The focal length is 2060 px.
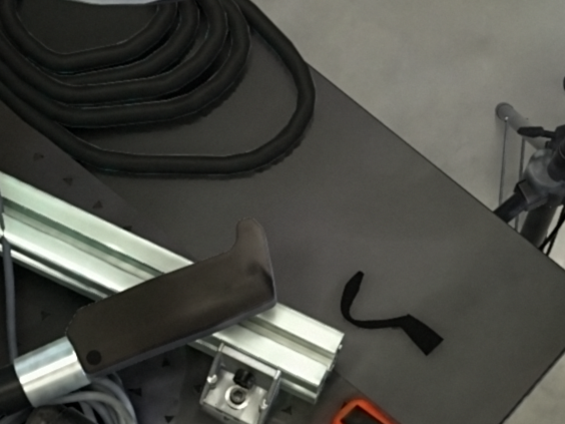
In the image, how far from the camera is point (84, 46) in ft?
4.45

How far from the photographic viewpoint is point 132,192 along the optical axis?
131.8 cm

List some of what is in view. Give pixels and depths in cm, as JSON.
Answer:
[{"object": "black handheld cylinder", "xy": [122, 316], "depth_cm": 120.3}]

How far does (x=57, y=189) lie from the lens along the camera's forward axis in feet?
4.29

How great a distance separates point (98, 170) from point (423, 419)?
0.26 m

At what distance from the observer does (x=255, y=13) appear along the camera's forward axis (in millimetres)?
1360

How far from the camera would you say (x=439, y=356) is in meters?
1.29

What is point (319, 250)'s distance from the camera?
4.298 ft

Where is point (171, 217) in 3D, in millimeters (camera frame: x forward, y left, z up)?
(1313, 70, -3)

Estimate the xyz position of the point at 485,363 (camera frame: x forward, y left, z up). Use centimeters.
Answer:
(128.6, -12.7, -9.5)

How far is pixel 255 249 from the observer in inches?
47.55

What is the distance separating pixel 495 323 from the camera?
4.255 ft

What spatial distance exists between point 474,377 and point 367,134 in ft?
0.58

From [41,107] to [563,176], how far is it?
483 millimetres
